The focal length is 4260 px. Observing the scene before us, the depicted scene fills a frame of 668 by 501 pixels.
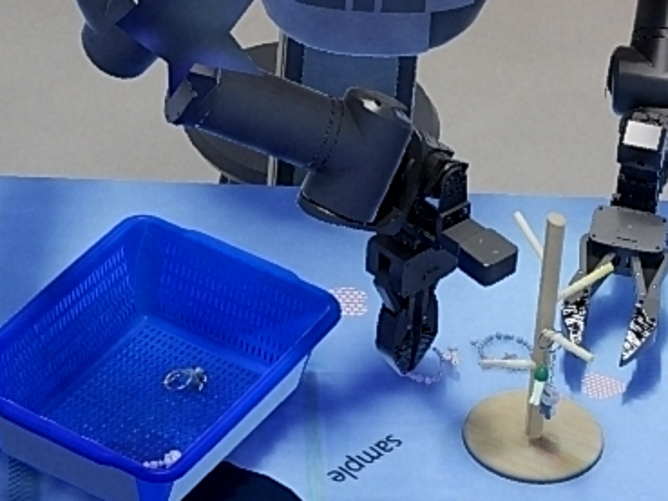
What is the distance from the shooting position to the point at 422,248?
13.916 ft

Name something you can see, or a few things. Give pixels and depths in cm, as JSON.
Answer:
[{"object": "wooden display tree", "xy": [563, 445], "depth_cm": 429.1}, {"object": "blue basket", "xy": [113, 362], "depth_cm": 435.3}]

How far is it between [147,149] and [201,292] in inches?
61.79

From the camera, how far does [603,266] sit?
13.833 ft

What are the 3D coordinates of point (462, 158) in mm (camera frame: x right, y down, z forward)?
(180, -129, 5964)

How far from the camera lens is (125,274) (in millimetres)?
4379

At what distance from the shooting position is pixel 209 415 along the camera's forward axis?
4.297 meters

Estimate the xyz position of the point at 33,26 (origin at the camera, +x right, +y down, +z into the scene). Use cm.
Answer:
(-43.4, -32.4, 614.9)

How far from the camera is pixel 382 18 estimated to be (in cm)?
430.6

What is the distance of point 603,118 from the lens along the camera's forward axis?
19.904ft

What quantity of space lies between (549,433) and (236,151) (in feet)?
3.150

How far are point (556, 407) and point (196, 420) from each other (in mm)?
369

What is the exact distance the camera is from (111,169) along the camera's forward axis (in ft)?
19.303

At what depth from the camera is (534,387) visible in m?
4.245
